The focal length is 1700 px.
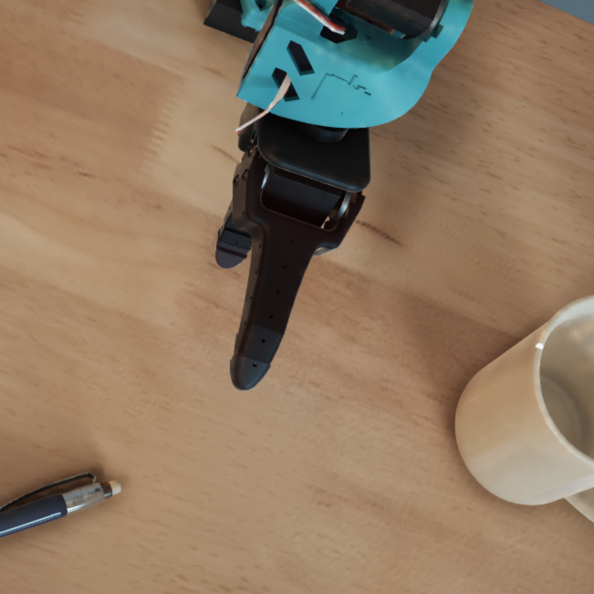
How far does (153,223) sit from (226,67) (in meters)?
0.091

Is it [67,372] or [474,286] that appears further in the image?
[474,286]

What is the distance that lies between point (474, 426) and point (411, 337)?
6.0cm

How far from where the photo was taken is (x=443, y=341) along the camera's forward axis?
0.816 meters

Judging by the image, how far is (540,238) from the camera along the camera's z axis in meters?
0.850

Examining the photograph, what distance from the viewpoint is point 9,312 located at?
0.754m

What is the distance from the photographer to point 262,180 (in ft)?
2.142

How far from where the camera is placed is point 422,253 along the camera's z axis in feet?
2.713

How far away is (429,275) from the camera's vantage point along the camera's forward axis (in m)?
0.824

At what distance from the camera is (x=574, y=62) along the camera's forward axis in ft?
2.915

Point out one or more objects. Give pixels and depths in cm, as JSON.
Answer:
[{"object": "white mug", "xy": [540, 395], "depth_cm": 71.1}, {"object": "dark blue pen", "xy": [37, 509], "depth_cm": 72.0}]

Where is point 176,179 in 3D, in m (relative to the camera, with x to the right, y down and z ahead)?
(-0.057, -0.055, 0.798)

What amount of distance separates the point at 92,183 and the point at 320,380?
13.9 centimetres

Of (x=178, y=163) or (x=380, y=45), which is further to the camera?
(x=178, y=163)

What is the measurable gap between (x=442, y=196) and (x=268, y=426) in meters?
0.152

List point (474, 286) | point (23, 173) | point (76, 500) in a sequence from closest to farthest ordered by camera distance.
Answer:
point (76, 500)
point (23, 173)
point (474, 286)

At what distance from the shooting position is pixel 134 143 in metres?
0.797

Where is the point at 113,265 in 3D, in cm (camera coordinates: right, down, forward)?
(-8.4, -1.4, 77.6)
